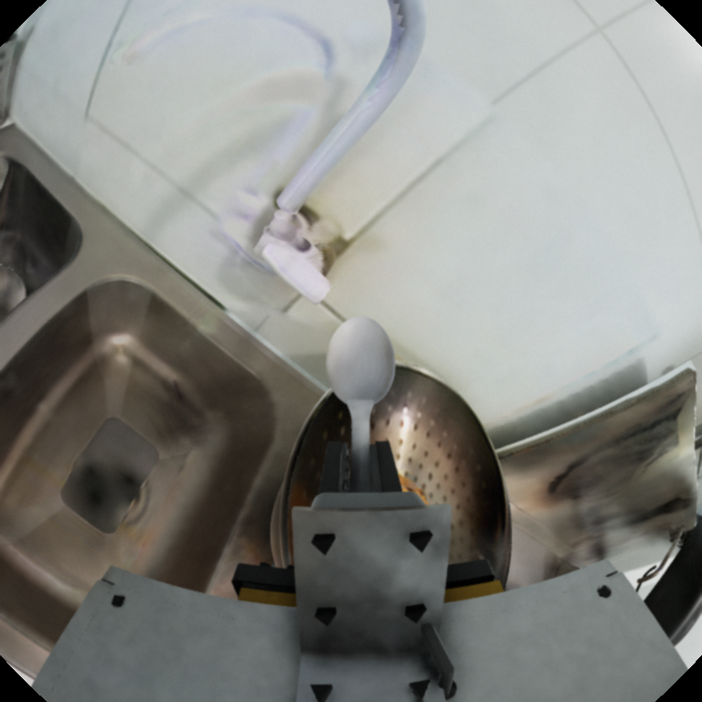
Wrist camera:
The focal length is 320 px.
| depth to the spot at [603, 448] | 321 millimeters |
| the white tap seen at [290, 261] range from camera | 265 millimeters |
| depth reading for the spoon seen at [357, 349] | 188 millimeters |
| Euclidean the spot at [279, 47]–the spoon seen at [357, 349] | 270 millimeters |
